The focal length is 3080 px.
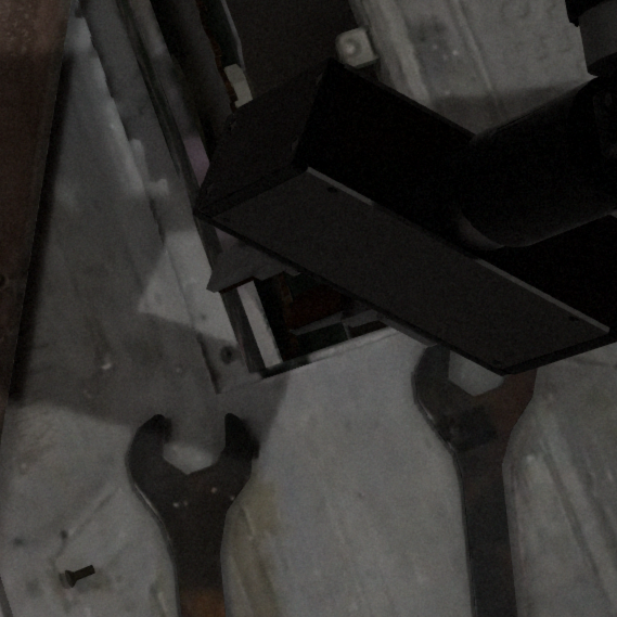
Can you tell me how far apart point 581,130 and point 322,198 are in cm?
11.5

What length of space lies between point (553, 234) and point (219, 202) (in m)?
0.130

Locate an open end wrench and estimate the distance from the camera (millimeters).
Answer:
[473,419], 1336 millimeters

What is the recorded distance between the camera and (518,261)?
109.0cm

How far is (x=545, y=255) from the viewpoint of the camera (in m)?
1.096

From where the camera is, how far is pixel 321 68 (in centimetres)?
107.3

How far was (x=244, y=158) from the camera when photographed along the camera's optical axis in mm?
1102

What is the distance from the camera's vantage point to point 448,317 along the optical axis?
1.137 m

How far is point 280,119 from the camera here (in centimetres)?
108.7

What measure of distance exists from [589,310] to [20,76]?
1.229ft

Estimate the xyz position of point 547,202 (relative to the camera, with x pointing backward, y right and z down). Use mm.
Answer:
(-1020, 79, -35)

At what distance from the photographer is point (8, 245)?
53.20 inches

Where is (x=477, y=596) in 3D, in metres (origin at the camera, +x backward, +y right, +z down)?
(-1.313, 0.072, 0.123)

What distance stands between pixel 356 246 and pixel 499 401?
25.2 centimetres

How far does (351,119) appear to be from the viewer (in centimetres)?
106.9
